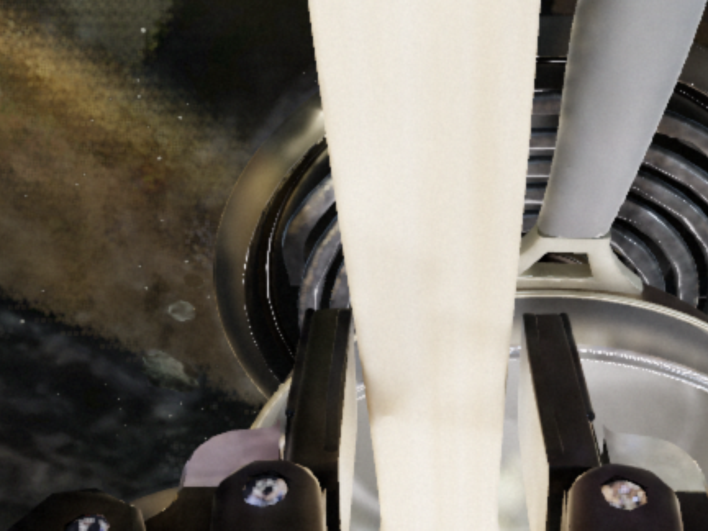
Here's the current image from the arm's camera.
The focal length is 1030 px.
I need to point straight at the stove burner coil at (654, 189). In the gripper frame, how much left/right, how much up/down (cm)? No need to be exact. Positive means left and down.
(-8, 5)

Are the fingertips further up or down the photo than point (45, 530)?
up

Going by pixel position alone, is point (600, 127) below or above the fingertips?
above

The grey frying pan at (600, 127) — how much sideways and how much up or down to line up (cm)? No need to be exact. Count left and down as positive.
(-4, 0)

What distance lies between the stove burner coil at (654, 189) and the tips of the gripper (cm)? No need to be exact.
21

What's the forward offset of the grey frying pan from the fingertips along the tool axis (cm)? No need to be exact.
10

